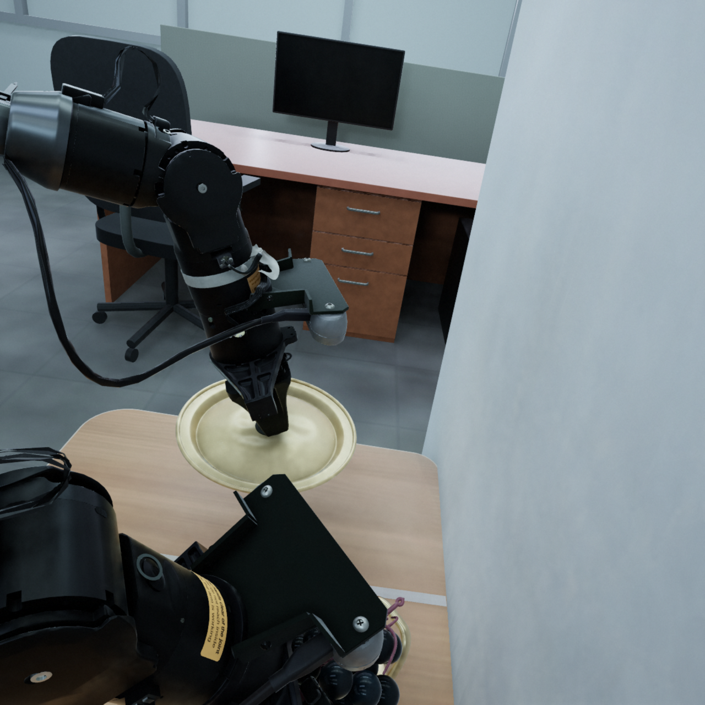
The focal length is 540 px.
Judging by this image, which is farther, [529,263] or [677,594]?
[529,263]

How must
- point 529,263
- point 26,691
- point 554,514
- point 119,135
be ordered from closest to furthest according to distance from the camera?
point 26,691, point 554,514, point 119,135, point 529,263

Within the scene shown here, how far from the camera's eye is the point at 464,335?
2.150 feet

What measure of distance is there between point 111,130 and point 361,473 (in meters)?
0.47

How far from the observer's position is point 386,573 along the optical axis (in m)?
0.55

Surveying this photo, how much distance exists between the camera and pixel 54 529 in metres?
0.18

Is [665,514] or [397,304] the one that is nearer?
[665,514]

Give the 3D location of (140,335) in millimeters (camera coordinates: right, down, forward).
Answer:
(-838, -69, 2145)

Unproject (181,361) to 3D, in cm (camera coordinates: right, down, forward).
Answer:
(-69.2, 3.7, 219.5)

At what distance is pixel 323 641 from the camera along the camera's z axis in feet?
0.83

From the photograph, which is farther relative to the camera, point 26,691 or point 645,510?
point 645,510

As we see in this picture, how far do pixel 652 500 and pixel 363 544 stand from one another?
0.40m

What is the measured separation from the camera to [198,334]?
2402mm

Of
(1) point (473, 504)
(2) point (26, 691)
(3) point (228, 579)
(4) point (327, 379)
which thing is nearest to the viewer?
(2) point (26, 691)

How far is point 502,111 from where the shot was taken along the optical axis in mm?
609

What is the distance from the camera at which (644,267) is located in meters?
0.25

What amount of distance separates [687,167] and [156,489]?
1.863 feet

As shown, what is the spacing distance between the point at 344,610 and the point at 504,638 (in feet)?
0.51

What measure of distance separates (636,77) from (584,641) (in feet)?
0.94

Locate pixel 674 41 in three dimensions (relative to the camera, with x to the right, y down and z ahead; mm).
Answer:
(151, -146, 255)

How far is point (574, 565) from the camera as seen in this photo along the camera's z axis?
10.64 inches

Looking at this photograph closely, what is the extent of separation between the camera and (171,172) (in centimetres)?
34.8

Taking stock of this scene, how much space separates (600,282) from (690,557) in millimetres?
155
